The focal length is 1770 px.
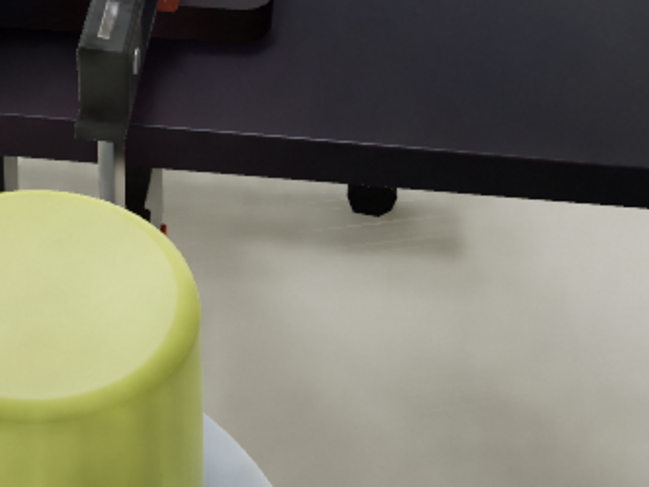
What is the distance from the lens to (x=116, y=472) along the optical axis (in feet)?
0.519

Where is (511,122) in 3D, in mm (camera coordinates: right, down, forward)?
(58, -38, 560)

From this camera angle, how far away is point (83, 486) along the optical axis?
15.7 centimetres

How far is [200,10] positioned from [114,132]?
0.079 metres

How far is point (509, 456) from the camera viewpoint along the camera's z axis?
1.540 metres

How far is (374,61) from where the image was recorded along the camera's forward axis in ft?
1.889

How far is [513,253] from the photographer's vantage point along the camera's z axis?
1.726 m

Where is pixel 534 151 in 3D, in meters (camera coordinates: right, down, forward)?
(0.064, -0.028, 0.550)

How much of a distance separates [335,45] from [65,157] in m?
0.096

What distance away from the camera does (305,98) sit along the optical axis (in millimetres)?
559

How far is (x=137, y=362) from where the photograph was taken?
15.6 cm

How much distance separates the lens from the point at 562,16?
601 mm

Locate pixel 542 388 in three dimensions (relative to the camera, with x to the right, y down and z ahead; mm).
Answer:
(195, 130, 1602)

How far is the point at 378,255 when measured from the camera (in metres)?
1.704
